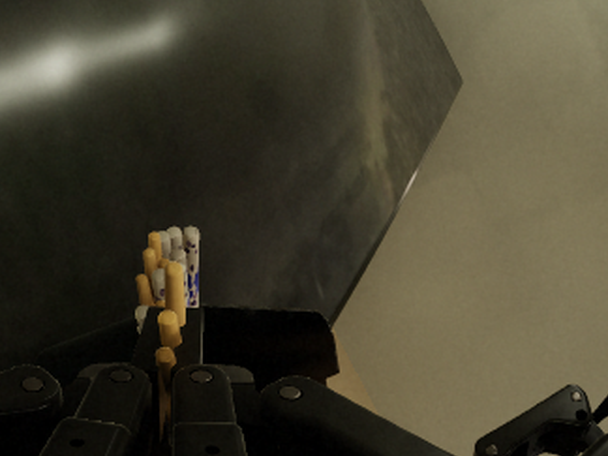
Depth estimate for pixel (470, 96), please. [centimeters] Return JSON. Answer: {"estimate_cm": 160.3}
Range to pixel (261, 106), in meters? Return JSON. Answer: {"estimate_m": 0.607}
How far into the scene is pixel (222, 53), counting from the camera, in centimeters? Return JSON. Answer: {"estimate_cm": 57.6}
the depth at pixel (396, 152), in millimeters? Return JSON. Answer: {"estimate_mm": 907}
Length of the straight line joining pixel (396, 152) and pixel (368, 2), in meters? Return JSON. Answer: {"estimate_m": 0.372}
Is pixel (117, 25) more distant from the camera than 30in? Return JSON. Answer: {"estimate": false}
